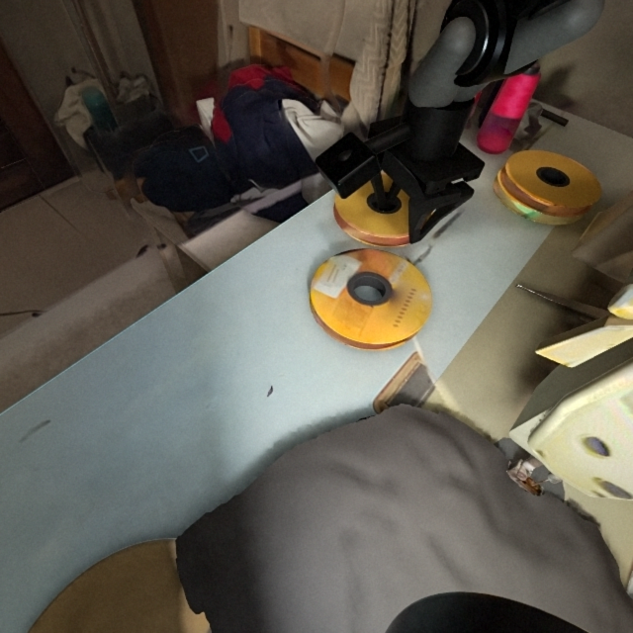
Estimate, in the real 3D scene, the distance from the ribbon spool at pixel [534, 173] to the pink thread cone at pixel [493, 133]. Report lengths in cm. Roughly 9.8cm
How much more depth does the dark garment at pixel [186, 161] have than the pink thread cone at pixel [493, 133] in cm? Roughly 36.0cm
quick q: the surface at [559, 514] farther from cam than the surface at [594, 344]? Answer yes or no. Yes
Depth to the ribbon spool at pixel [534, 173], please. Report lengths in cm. Roughly 48.0cm
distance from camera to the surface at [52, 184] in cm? Roughly 158.2cm
